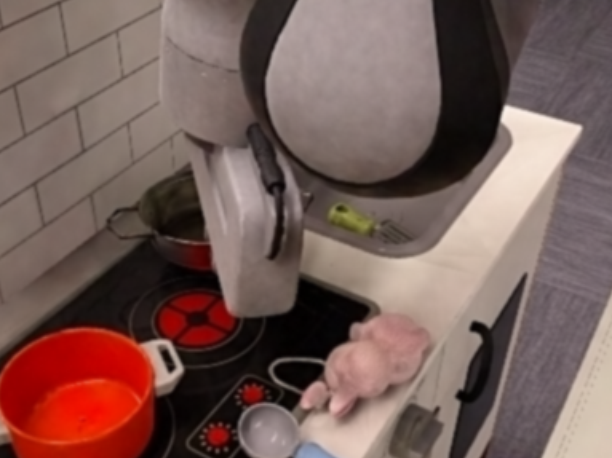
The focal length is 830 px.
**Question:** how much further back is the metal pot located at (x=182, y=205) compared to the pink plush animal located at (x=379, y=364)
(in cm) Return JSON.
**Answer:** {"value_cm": 12.5}

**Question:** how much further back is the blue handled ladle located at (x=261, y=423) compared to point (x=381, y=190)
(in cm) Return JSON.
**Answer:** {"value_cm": 15.9}

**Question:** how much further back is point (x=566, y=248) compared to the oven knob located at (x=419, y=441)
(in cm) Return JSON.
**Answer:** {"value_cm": 113.4}

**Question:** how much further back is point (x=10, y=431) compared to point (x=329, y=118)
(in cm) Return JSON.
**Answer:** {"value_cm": 13.2}

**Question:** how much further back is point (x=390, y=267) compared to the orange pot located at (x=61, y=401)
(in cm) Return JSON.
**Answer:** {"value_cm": 12.2}

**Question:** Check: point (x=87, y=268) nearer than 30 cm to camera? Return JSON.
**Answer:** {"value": false}

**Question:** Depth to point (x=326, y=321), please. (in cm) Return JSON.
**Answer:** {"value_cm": 55.2}

